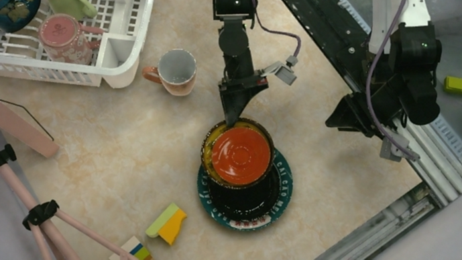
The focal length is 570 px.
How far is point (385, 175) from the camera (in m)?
1.244
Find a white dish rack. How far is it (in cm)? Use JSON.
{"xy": [121, 56], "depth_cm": 127.2}
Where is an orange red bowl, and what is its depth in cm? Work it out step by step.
Pixel: (246, 148)
Edge pixels: (211, 155), (270, 155)
Size in the image = 270 - 211 = 59 px
Physical size ~ 12.1 cm
Depth = focal length * physical size / size in the image = 570 * 12.1 / 59 = 116.9 cm
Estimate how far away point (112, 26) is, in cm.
129.3
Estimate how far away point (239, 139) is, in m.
1.184
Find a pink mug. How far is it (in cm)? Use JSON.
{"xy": [74, 44], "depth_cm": 117.9}
